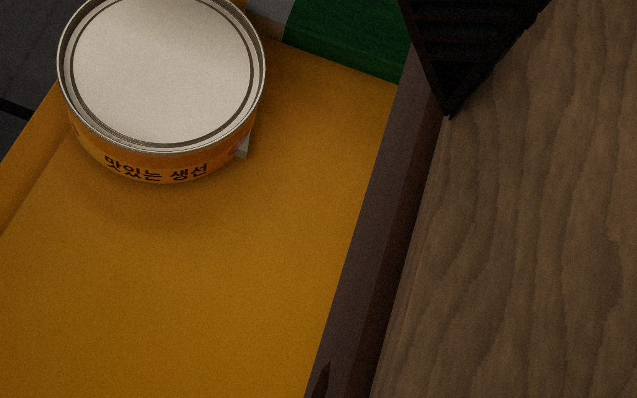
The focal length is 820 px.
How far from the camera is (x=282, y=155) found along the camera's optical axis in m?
0.322

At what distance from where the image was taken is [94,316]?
0.285 metres

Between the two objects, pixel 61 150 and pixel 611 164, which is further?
pixel 61 150

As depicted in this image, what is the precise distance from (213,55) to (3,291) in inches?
4.41

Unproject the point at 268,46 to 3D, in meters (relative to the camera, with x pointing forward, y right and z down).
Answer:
(0.341, -0.021, -0.064)

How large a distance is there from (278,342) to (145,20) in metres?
0.128

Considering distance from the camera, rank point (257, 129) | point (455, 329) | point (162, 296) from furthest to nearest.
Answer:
point (257, 129), point (162, 296), point (455, 329)

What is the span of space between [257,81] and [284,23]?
4.0 centimetres

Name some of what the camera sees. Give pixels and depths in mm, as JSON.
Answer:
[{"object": "round can", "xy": [193, 92], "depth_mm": 295}]

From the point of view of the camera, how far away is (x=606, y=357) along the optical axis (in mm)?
134

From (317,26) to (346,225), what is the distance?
83 mm

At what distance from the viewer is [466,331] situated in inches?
5.17

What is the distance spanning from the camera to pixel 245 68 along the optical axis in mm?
303

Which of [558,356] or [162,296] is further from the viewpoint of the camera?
[162,296]

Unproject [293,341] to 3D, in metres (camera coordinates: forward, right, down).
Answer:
(0.294, -0.009, 0.051)

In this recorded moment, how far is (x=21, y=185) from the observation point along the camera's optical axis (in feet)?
1.008

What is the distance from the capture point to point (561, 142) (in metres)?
0.149

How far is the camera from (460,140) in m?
0.145
